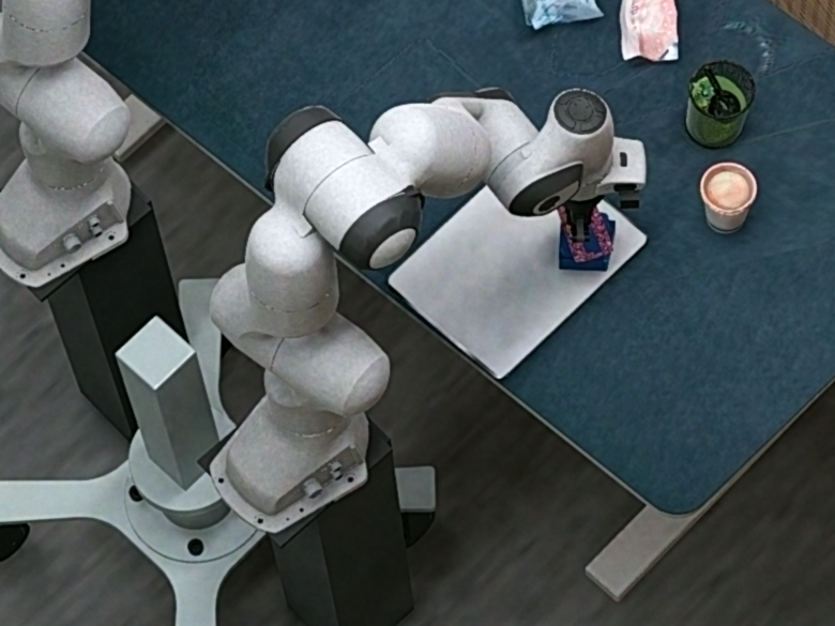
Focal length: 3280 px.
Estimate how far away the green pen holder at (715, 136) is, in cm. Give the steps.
Real size ≈ 13.4 cm
Edges: (702, 147), (731, 61)
Size in pixels = √((731 - 702)² + (147 - 61)²) = 91 px
Depth = focal length · real size / size in pixels = 3280 · 13.4 / 91 = 483.0 cm
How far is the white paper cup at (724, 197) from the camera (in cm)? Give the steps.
Real size ≈ 7.2 cm
Edges: (702, 197), (754, 197)
Size in pixels = 754 - 702 = 52 px
Depth = focal length · real size / size in pixels = 3280 · 7.2 / 52 = 454.2 cm
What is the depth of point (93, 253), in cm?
456.3
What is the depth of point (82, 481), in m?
4.984
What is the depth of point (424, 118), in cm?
389.4
